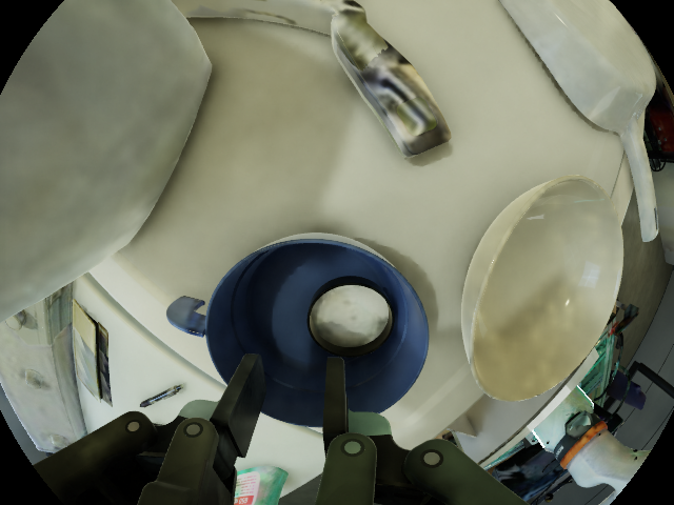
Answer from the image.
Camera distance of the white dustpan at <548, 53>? 10.4 cm
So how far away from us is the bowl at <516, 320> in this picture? 15.7 cm
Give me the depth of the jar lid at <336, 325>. 15.5 cm
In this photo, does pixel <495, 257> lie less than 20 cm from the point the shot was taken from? yes
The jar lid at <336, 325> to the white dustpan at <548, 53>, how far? 26.1 cm
